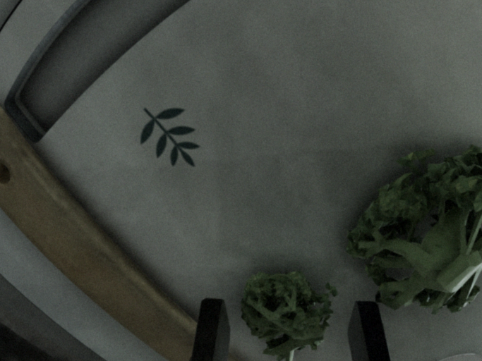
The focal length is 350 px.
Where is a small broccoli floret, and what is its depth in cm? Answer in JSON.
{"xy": [272, 292], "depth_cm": 9.8}
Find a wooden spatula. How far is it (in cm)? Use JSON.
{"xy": [139, 313], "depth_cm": 11.7}
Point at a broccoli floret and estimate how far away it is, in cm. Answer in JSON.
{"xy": [443, 276], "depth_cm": 7.4}
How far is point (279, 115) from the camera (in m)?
0.088
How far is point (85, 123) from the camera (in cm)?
8.5
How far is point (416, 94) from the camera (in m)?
0.086
